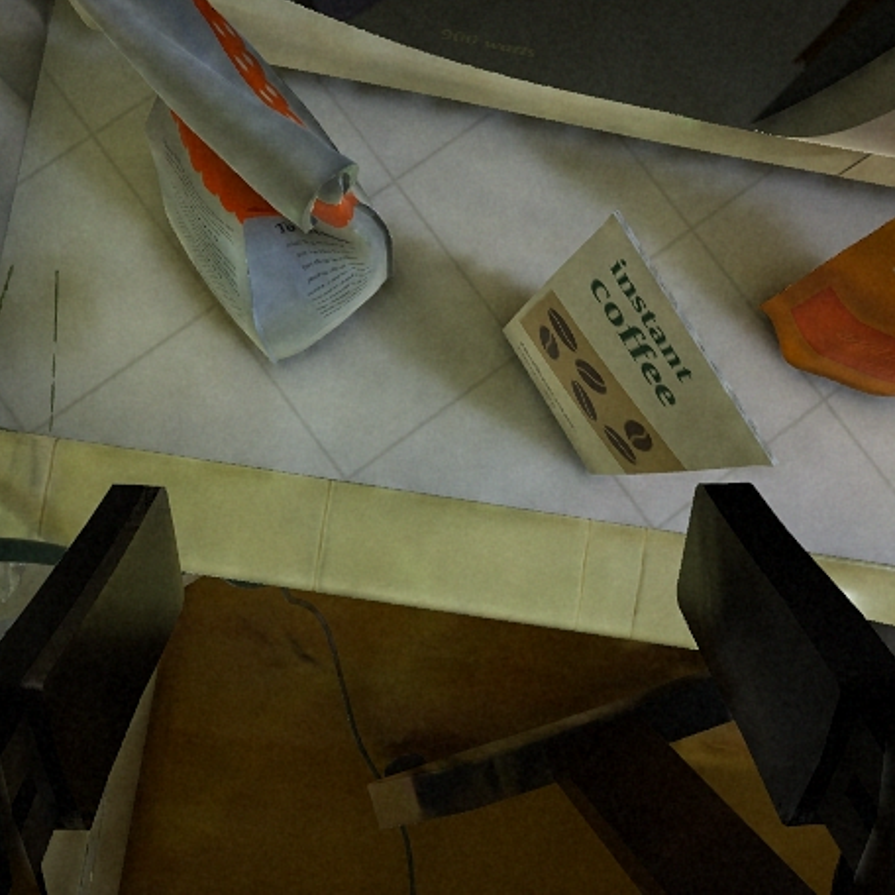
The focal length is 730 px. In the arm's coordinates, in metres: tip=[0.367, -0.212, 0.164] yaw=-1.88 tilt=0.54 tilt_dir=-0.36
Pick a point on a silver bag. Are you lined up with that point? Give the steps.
Silver bag: at (236, 159)
Where the gripper would land: (407, 470)
Error right in the picture: about -0.051 m
Error up in the picture: about 0.090 m
Picture right, in the arm's axes = (cos(yaw), sin(yaw)) = (cos(-1.88), sin(-1.88)) = (-0.304, -0.953)
Picture up, in the arm's axes = (-sin(yaw), cos(yaw)) = (0.953, -0.304)
Move = error right * picture right + error up * picture up = -0.051 * (-0.304, -0.953) + 0.090 * (0.953, -0.304) = (0.101, 0.021) m
New position = tip + move = (0.367, -0.212) + (0.101, 0.021) = (0.468, -0.191) m
Distance to move = sqrt(0.101^2 + 0.021^2) = 0.103 m
Lined up (within 0.02 m)? 0.103 >= 0.02, so no
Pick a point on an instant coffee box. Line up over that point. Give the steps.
Instant coffee box: at (670, 415)
Where the gripper would land: (407, 470)
Error right in the picture: about 0.085 m
Error up in the picture: about 0.021 m
Picture right, in the arm's axes = (cos(yaw), sin(yaw)) = (cos(-1.88), sin(-1.88)) = (-0.304, -0.953)
Picture up, in the arm's axes = (-sin(yaw), cos(yaw)) = (0.953, -0.304)
Move = error right * picture right + error up * picture up = 0.085 * (-0.304, -0.953) + 0.021 * (0.953, -0.304) = (-0.006, -0.087) m
New position = tip + move = (0.367, -0.212) + (-0.006, -0.087) = (0.361, -0.299) m
Distance to move = sqrt((-0.006)^2 + (-0.087)^2) = 0.087 m
Lined up to begin with (within 0.02 m)? 0.087 >= 0.02, so no
